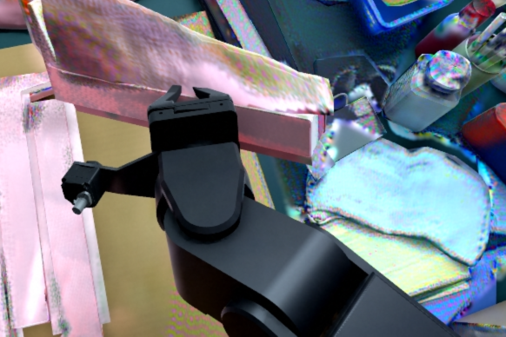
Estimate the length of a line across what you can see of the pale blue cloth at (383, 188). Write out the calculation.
Actual size ≈ 23.6 cm
Endpoints: (326, 172), (490, 218)
Size in pixels = √((490 - 326)² + (218 - 172)²) = 170 px
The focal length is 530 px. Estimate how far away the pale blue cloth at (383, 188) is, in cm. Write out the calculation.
Distance from the camera = focal length · actual size / size in pixels = 530 · 23.6 / 170 = 73.6 cm
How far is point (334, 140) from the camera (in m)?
0.741
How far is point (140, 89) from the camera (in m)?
0.491
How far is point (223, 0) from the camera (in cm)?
79.9
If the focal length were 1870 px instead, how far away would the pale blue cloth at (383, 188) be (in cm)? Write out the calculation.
Distance from the camera = focal length · actual size / size in pixels = 1870 · 23.6 / 170 = 259.6 cm
